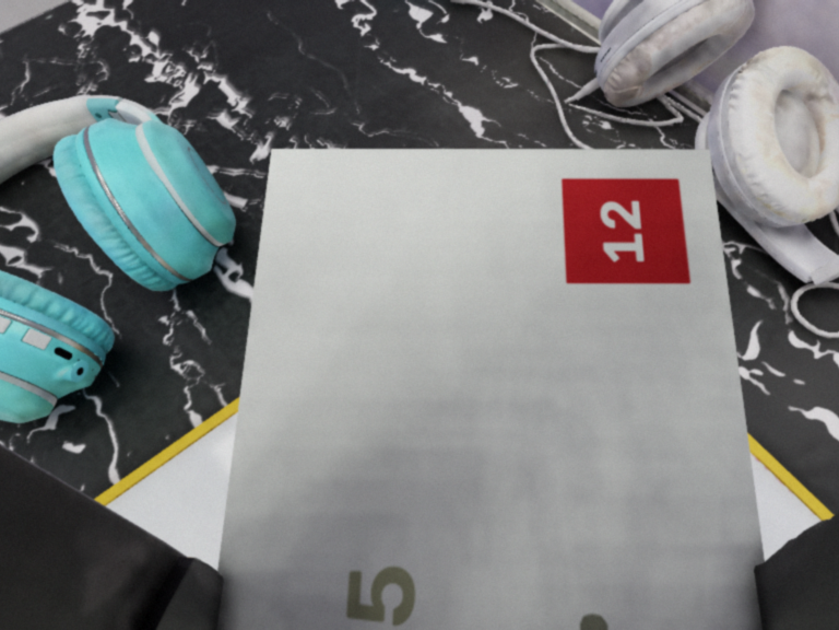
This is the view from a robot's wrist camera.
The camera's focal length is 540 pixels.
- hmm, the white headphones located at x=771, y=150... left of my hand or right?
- Right, as far as I can tell.
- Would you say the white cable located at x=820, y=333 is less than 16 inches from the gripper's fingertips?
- yes
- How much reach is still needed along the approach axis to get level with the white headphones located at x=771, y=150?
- About 20 centimetres.
